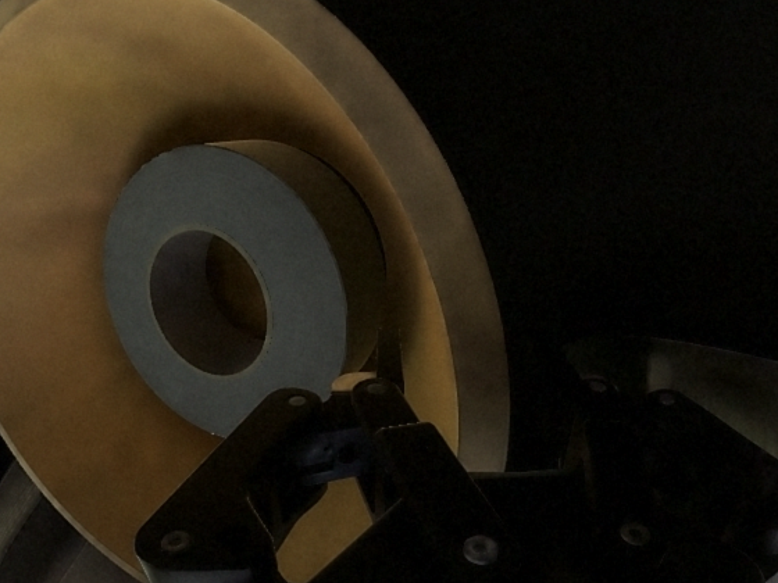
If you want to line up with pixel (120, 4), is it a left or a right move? left
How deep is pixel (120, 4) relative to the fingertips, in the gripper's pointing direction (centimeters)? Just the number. 2.2
